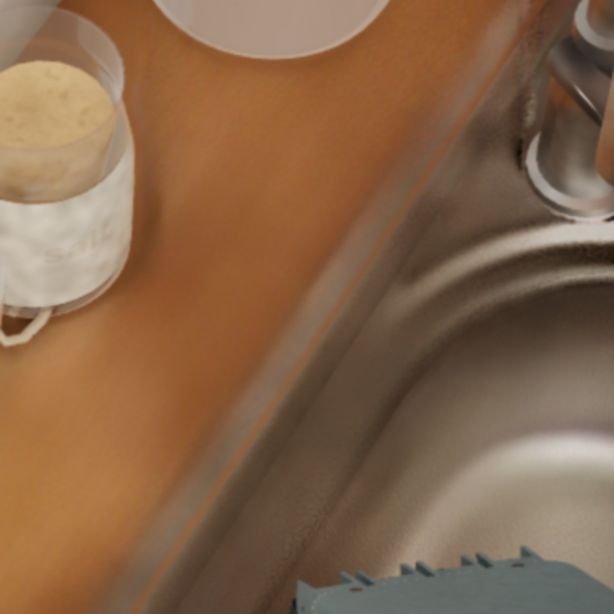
**How far is the glass jar at (69, 197) from me, looking through this camera? Answer in a sentence.**
The estimated depth of the glass jar at (69, 197) from the camera is 1.60 m.

**camera to the spot at pixel (52, 374) distance pls
Answer in a sentence.**
The spot at pixel (52, 374) appears at a camera distance of 1.66 m.

**Need depth of the spot at pixel (151, 332) from the camera. Answer in a sentence.**
The range from the camera to the spot at pixel (151, 332) is 1.68 m.

**How far into the scene is the spot at pixel (376, 213), counting from the camera? Answer in a sentence.**
Measured from the camera, the spot at pixel (376, 213) is 1.72 m away.

**How far off is the spot at pixel (428, 169) from whoever took this picture? Answer in a sentence.**
Measured from the camera, the spot at pixel (428, 169) is 1.73 m away.

**From this vantage point, how far off is the spot at pixel (543, 283)? Answer in a sentence.**
The estimated depth of the spot at pixel (543, 283) from the camera is 1.70 m.

**Is the spot at pixel (216, 138) nearer than 0.8 m to the camera or not? (yes/no)**
No

